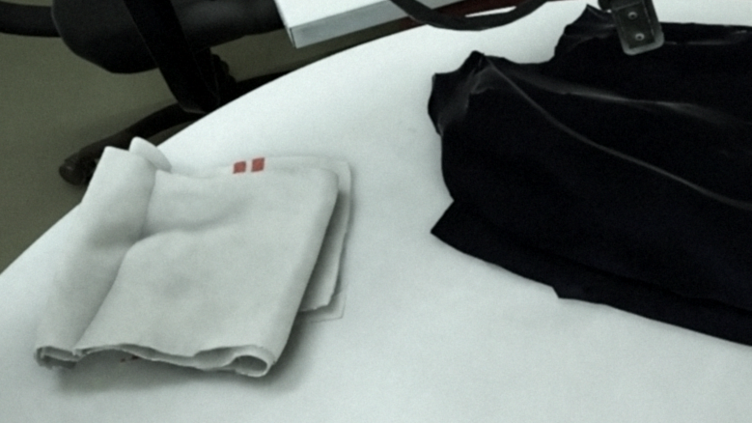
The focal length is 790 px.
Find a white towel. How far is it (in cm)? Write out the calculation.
Location: (220, 230)
Opposite edges: (61, 252), (338, 265)
Span in pixels = √((338 - 61)² + (265 - 252)²) = 277 px
Real span ≈ 17.0 cm
Distance from the camera = focal length · real span / span in pixels = 790 · 17.0 / 277 = 48.5 cm
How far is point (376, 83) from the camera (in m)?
0.648
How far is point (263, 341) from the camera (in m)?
0.436
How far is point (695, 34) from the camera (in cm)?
60.7
